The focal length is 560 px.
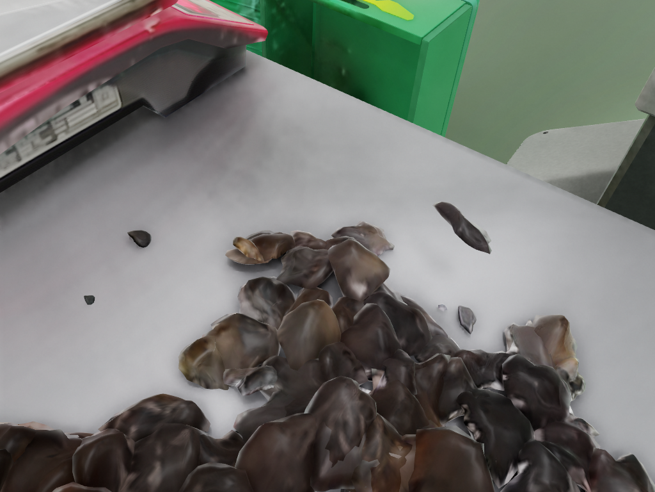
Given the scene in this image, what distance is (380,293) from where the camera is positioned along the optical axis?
1.032 feet

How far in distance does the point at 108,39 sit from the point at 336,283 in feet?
0.691

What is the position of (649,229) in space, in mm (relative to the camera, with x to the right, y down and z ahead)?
(221, -12, 388)

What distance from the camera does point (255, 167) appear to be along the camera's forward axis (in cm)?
40.9

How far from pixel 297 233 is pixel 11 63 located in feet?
0.602

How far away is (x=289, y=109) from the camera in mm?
455

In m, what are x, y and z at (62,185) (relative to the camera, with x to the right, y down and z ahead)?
(-0.183, -0.042, 0.390)

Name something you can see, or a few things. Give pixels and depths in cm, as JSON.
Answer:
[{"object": "wood ear mushroom", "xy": [291, 453], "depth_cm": 24.7}]

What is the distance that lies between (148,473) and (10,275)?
16.5 cm

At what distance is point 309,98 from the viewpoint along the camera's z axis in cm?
46.5

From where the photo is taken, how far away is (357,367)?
0.295m

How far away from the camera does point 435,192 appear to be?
0.401 meters

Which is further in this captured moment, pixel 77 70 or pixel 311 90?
pixel 311 90

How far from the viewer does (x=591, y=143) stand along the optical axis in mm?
1054

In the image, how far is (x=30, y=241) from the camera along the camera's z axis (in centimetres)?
35.7

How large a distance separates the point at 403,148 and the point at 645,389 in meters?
0.227

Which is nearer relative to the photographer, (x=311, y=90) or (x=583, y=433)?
(x=583, y=433)
